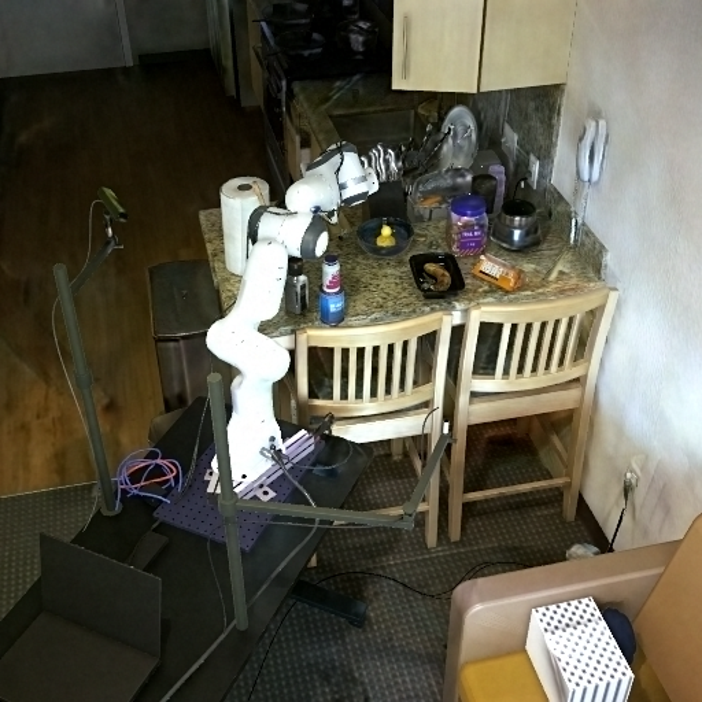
Operator: depth check: the dotted box at (579, 660) vs the spot at (265, 187), which is farther
Robot: spot at (265, 187)
Operator: what is distance between the spot at (314, 390) and the dark bowl at (369, 241)
Answer in m.
Robot: 0.53
Operator: In this picture, how far from the camera is the wooden chair at (534, 372)? Answer in m.
Robot: 3.35
Operator: Can you tell how much farther the camera is from the spot at (74, 517) than from the spot at (436, 269)? Answer in m.
Robot: 0.50
Operator: how far away is the dark bowl at (369, 241) from the camera in this shot
Answer in m.
Robot: 3.37
Operator: how far the spot at (613, 76) from the spot at (167, 462)
Answer in m.
Robot: 1.71
